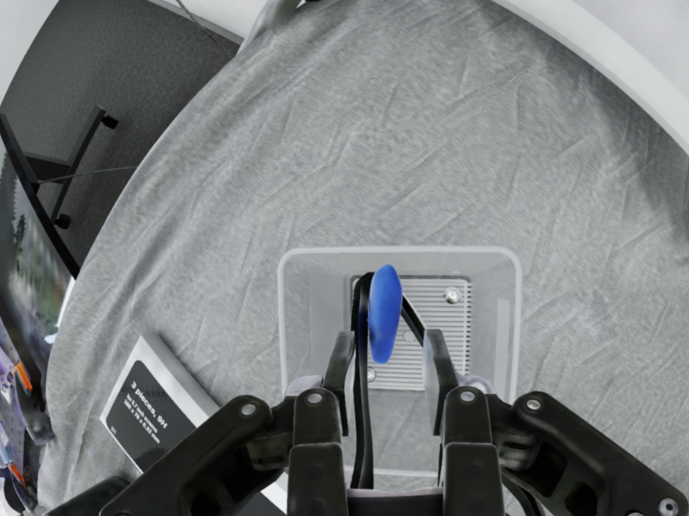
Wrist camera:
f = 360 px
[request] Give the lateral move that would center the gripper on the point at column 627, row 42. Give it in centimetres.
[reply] right: 16.1 centimeters
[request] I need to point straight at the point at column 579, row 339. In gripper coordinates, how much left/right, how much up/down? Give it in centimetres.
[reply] right: 12.6 centimeters; down: 3.4 centimeters
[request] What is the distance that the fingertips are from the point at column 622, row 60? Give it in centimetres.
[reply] 24.5 centimeters
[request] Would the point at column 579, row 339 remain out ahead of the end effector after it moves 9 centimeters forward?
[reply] no
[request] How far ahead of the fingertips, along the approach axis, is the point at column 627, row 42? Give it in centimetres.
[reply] 9.1 centimeters
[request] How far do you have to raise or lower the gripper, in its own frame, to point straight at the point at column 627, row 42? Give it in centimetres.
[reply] up: 16.7 centimeters
